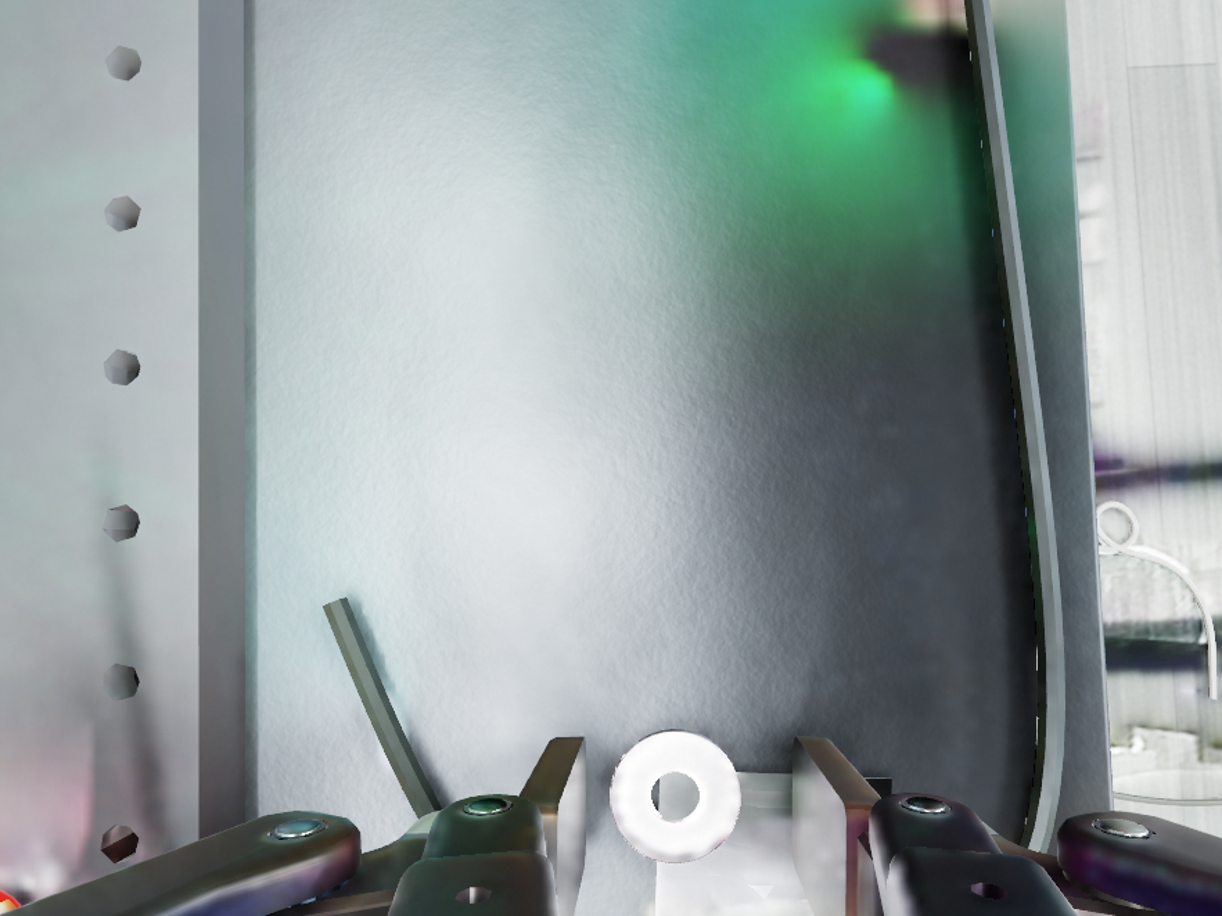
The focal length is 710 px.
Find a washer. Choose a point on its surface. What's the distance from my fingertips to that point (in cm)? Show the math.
Where the fingertips would meet: at (689, 793), depth ≈ 12.4 cm
Washer: at (667, 749), depth ≈ 12.3 cm
Forward = object depth - fingertip depth = 12.3 - 12.4 = -0.1 cm
Right of the fingertips ≈ -0.4 cm
Down from the fingertips ≈ -0.8 cm
Total distance = √(forward² + right² + down²) = √((-0.1)² + (-0.4)² + (-0.8)²) = 0.9 cm
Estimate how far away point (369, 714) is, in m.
0.121
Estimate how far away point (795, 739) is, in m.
0.121
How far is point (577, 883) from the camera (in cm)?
10.8
